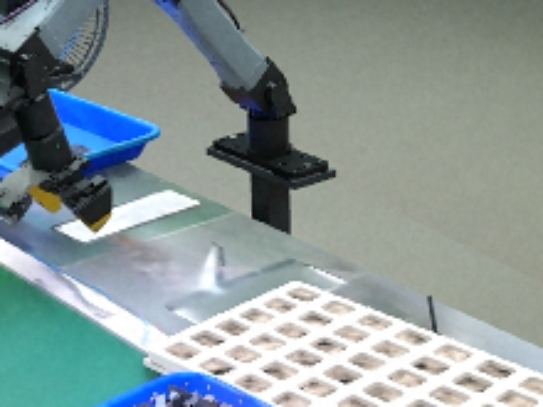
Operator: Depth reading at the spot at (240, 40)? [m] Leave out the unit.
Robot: 2.02
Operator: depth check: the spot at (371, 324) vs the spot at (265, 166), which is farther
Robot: spot at (265, 166)
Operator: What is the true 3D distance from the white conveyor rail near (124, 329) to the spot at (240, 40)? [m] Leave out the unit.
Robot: 0.53
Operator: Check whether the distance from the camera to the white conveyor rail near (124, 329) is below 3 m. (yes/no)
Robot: Yes
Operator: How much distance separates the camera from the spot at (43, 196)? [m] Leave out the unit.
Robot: 1.94
